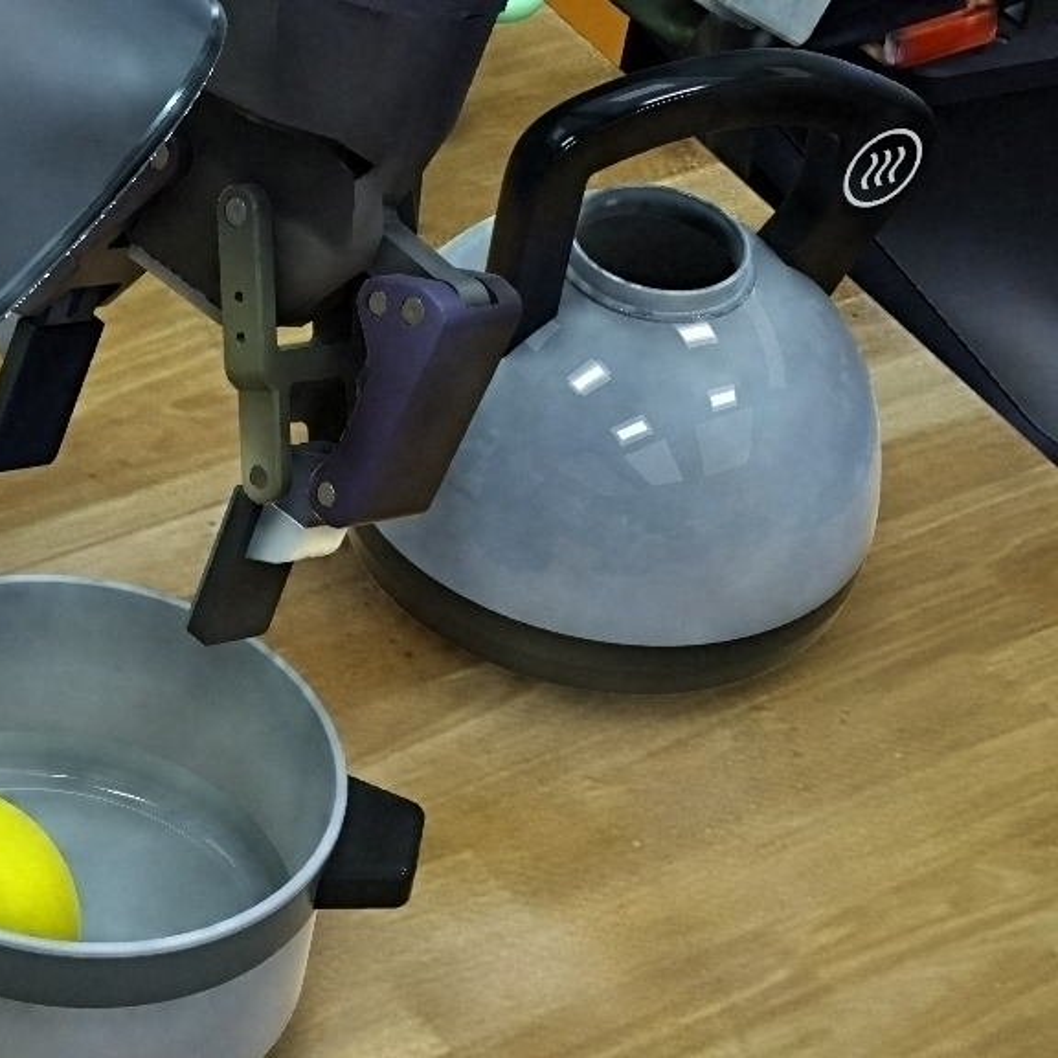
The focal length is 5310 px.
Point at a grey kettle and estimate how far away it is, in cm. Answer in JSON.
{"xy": [695, 491], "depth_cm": 129.1}
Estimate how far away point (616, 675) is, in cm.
131.3
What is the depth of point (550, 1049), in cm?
122.3
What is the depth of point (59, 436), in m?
1.209
